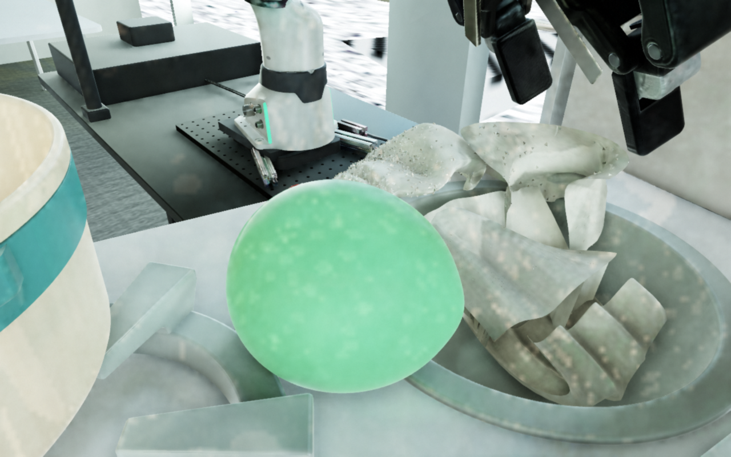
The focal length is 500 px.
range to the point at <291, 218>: 0.132 m.
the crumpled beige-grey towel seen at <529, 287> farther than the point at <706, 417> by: 0.067 m.
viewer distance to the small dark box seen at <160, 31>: 1.384 m.
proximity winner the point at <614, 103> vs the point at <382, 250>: The point at <382, 250>.
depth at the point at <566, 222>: 0.271 m.
